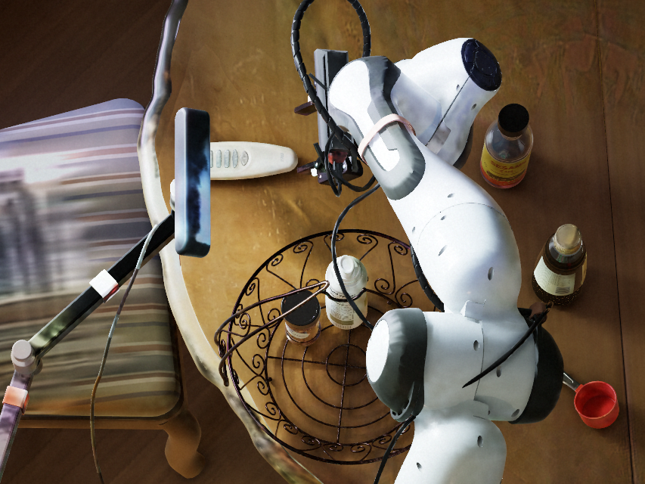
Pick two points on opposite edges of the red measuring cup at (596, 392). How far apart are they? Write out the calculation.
Physical span: about 5.2 cm
Endpoints: (574, 404), (611, 386)
Span in pixels = sqrt((611 - 574)^2 + (404 - 386)^2) = 41 px
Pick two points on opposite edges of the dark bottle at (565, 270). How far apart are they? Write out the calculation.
Physical span: about 6.5 cm
Endpoints: (535, 263), (585, 276)
Span in pixels = sqrt((585 - 535)^2 + (276 - 263)^2) = 52 px
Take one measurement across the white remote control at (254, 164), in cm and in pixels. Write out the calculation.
Physical span: about 4.8 cm
Endpoints: (254, 142), (254, 177)
Span in pixels = 177 - 142 = 35 px
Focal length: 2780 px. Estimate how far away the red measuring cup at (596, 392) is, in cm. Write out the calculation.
Distance from the camera = focal length * physical span / span in pixels = 2780 * 5.2 / 41 = 352.6 cm
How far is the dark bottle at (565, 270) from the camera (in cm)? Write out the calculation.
Distance from the camera = focal length * physical span / span in pixels = 2780 * 6.5 / 52 = 347.5 cm
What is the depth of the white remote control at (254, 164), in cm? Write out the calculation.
Distance from the camera = focal length * physical span / span in pixels = 2780 * 4.8 / 35 = 381.3 cm
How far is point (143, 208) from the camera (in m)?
3.969
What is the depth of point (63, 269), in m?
3.935
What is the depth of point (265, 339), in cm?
360.2
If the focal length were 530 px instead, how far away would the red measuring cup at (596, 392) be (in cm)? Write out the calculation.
Distance from the camera = focal length * physical span / span in pixels = 530 * 5.2 / 41 = 67.2 cm
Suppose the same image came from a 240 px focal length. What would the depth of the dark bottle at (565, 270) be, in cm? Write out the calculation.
Distance from the camera = focal length * physical span / span in pixels = 240 * 6.5 / 52 = 30.0 cm
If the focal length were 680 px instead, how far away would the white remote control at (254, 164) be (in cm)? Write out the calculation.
Distance from the camera = focal length * physical span / span in pixels = 680 * 4.8 / 35 = 93.3 cm
